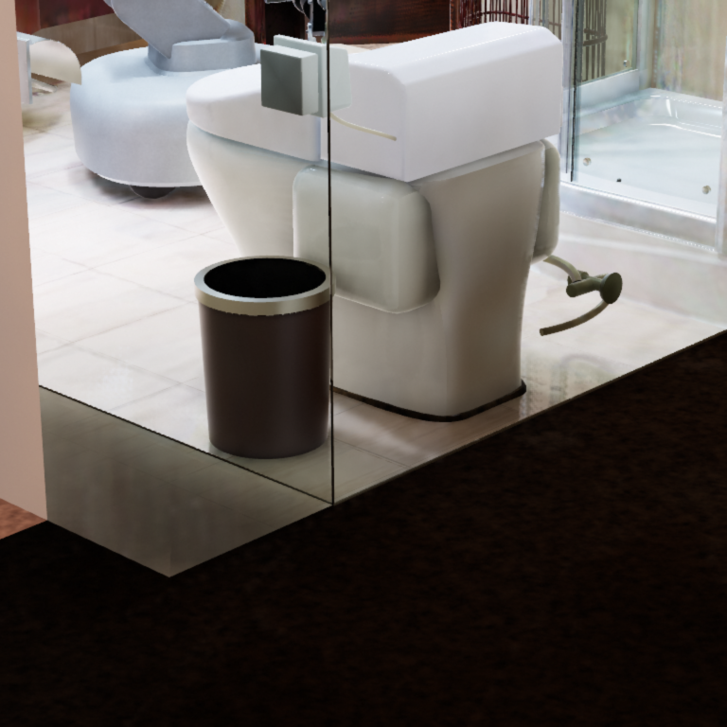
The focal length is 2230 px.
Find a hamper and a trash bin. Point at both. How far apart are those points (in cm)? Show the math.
Hamper: pixel (464, 14), depth ≈ 545.4 cm
Trash bin: pixel (273, 383), depth ≈ 359.2 cm
Gap in the image plane ≈ 101.6 cm
Depth gap = 545.4 − 359.2 = 186.2 cm
Total distance = √(gap in the image plane² + depth gap²) = √(101.6² + 186.2²) = 212.1 cm
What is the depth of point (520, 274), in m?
3.802
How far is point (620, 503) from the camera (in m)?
3.465
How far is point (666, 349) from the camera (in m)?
4.062
